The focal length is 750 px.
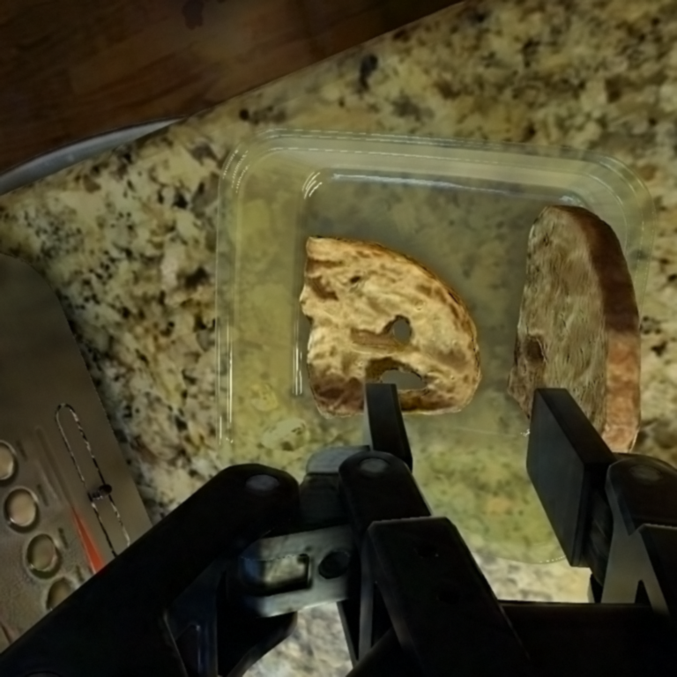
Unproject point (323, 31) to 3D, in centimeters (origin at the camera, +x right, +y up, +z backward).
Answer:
(-2.5, 50.2, -122.4)

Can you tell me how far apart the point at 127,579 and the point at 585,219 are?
0.229 m

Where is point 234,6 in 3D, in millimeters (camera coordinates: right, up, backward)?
(-175, 557, -1257)

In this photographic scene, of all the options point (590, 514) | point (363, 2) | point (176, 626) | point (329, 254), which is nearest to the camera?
point (176, 626)

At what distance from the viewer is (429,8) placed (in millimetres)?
1164

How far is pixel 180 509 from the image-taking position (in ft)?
0.361

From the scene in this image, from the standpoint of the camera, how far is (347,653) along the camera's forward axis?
418 millimetres

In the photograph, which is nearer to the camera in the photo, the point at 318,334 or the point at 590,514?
the point at 590,514

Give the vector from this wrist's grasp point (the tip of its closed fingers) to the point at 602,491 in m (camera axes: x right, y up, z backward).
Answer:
(0.018, -0.007, 0.041)

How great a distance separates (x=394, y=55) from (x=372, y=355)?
131 millimetres

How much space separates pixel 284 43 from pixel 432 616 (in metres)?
1.281

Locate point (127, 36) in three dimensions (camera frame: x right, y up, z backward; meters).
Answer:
(-0.375, 0.536, -1.330)

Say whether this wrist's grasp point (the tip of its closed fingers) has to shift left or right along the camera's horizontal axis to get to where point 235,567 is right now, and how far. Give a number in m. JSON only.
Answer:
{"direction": "left", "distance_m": 0.045}

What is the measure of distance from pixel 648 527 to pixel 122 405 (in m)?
0.355

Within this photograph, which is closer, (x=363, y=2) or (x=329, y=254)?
(x=329, y=254)

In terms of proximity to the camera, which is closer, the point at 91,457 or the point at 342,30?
the point at 91,457

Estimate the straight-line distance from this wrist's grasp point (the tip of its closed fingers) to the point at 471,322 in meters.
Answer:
0.167

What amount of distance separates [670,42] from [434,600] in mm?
275

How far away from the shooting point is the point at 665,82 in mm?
293

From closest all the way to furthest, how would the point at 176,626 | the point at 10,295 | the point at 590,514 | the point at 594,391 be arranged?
the point at 176,626
the point at 590,514
the point at 594,391
the point at 10,295

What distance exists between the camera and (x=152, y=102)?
1351mm

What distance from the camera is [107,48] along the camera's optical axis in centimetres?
134.9

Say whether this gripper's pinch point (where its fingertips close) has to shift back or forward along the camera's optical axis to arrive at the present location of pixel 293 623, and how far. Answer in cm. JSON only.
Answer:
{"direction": "back", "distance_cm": 4.7}

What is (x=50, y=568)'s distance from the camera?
0.343m

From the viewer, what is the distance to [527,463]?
17.2 cm

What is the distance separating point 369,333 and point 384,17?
991 millimetres

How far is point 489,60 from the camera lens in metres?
0.310
